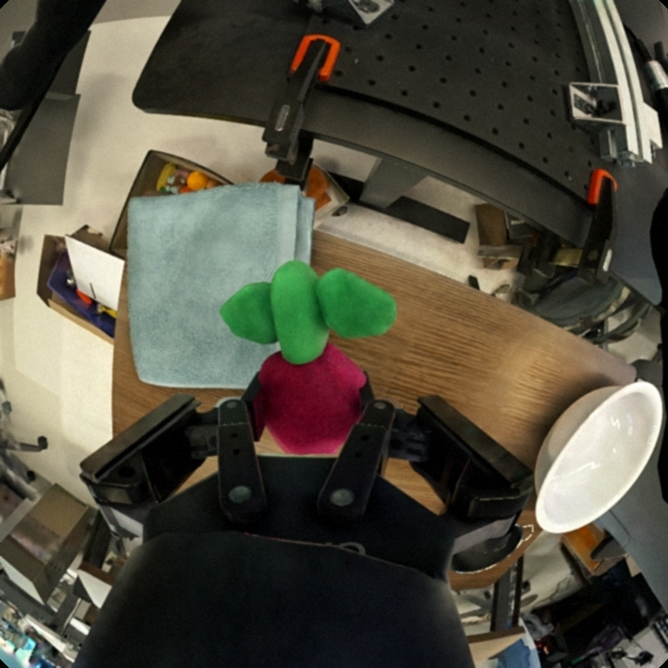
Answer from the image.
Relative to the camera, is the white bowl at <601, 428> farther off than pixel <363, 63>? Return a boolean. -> True
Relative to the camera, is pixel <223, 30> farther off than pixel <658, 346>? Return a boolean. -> False
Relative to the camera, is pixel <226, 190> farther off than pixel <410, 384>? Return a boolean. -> False
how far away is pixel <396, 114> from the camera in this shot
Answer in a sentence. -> Pixel <396, 114> is at a depth of 0.201 m.
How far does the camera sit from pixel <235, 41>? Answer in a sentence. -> From the lens, pixel <235, 41> is about 0.179 m away.
